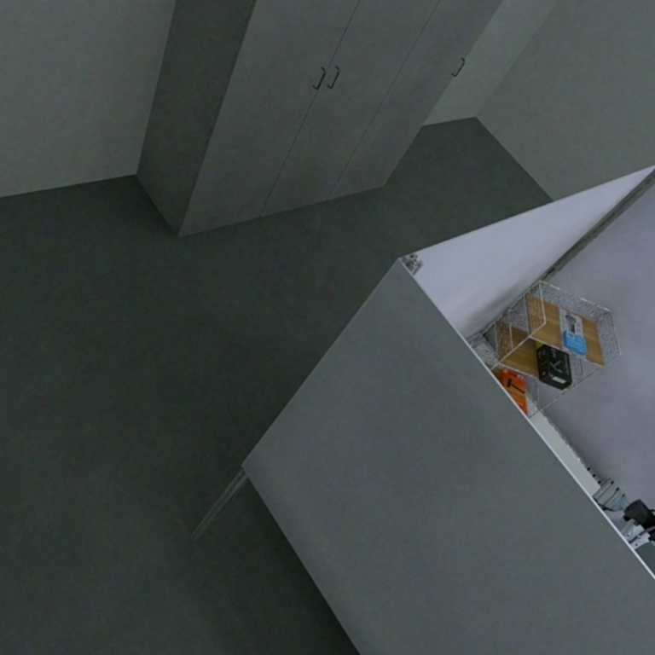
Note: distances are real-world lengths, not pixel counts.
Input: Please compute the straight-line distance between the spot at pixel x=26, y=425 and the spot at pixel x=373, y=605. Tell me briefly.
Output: About 1.53 m apart.
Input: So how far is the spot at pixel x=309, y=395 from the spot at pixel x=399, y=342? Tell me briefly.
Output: About 0.36 m apart.
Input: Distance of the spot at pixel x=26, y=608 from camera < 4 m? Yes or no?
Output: yes
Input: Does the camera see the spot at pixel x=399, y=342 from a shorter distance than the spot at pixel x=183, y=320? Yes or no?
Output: yes
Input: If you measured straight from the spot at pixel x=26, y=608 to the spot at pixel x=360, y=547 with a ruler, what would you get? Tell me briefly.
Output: Roughly 1.25 m in a straight line.
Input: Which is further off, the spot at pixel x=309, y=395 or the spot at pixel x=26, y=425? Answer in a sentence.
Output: The spot at pixel x=26, y=425 lies farther out.
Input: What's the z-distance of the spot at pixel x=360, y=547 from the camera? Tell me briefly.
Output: 1.53 m or so.
